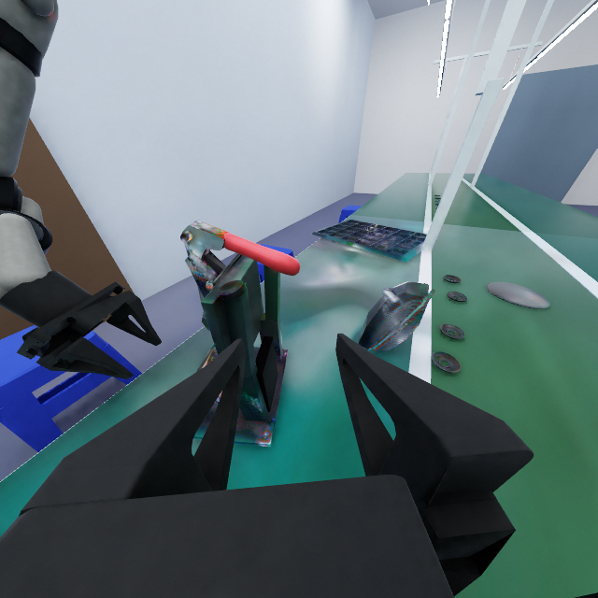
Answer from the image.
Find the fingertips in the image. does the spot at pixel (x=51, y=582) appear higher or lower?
lower
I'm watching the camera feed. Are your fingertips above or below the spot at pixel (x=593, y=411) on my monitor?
above
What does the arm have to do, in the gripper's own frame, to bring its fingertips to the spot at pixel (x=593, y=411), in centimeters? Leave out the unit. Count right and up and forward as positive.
(39.9, -17.9, 4.0)
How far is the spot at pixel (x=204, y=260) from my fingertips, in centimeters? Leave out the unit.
11.7
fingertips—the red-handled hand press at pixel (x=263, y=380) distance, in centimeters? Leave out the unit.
12.5
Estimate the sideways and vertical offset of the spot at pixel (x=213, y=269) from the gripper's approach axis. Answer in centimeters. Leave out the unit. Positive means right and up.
(-6.8, 1.4)
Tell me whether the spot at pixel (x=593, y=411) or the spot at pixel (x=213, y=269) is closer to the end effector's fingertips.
spot at pixel (x=213, y=269)
